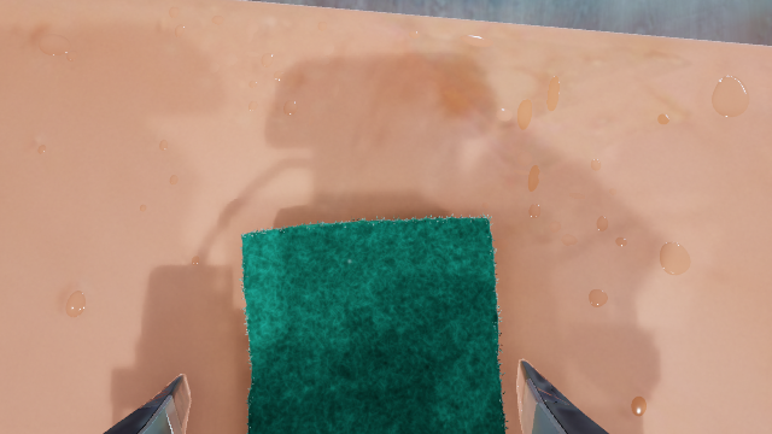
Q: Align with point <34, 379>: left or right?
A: Left.
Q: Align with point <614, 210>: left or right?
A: Right.
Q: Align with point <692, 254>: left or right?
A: Right.
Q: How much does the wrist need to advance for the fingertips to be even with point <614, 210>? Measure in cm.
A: 4.3 cm in the pointing direction.
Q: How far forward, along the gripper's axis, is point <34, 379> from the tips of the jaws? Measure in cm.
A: Point <34, 379> is 2.4 cm ahead.
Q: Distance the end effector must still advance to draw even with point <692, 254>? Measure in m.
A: Roughly 0.035 m.
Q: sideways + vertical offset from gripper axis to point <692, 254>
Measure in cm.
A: Shift 11.2 cm to the right and 2.1 cm up.
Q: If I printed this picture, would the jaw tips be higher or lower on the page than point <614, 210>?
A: In the picture, the jaw tips appear lower than point <614, 210>.
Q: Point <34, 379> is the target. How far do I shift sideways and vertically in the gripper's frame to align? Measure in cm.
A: The sideways and vertical offset from the gripper's axis to point <34, 379> is 10.8 cm to the left and 1.7 cm down.
